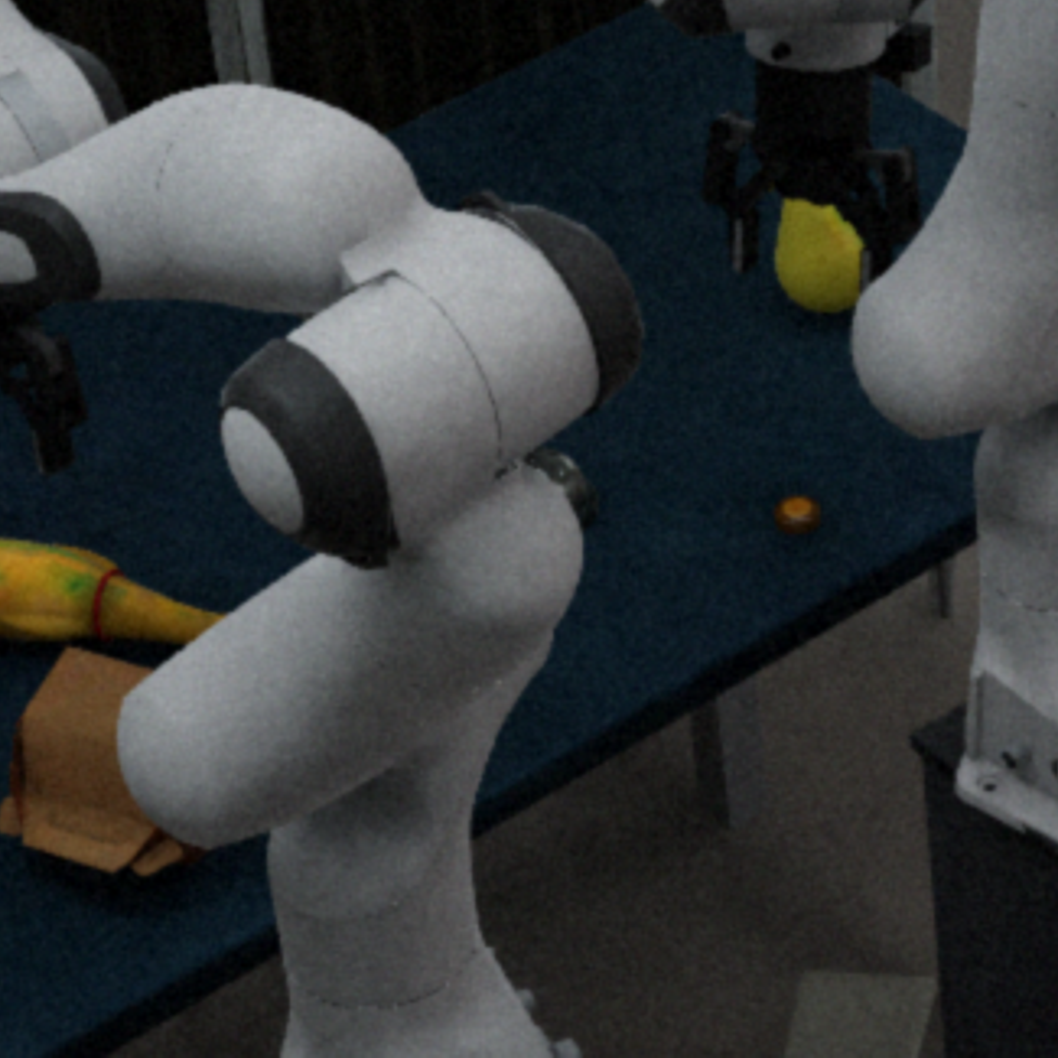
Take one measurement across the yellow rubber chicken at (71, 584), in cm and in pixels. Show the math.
True size: about 6.0 cm
Edge pixels: (71, 547), (71, 638)
Apparent size = 638 - 547 = 91 px
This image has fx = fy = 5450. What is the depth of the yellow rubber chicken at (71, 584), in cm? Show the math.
Depth = focal length * true size / apparent size = 5450 * 6.0 / 91 = 359.3 cm
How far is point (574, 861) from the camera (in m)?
4.361
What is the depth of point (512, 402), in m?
2.612
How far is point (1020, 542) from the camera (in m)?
3.198
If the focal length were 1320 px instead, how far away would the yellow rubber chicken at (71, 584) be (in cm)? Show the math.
Depth = focal length * true size / apparent size = 1320 * 6.0 / 91 = 87.0 cm
